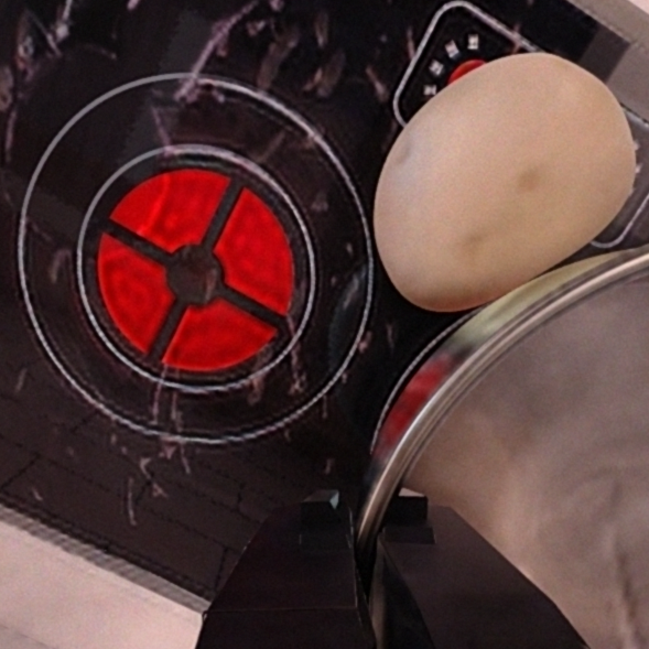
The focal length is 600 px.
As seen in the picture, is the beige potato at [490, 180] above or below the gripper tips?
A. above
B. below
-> A. above
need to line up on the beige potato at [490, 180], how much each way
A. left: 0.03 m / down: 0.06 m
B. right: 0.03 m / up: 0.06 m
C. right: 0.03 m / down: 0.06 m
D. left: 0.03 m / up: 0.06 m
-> B. right: 0.03 m / up: 0.06 m
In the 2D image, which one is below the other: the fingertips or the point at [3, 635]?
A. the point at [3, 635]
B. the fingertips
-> A. the point at [3, 635]
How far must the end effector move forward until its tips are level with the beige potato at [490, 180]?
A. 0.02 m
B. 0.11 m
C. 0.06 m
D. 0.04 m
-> D. 0.04 m
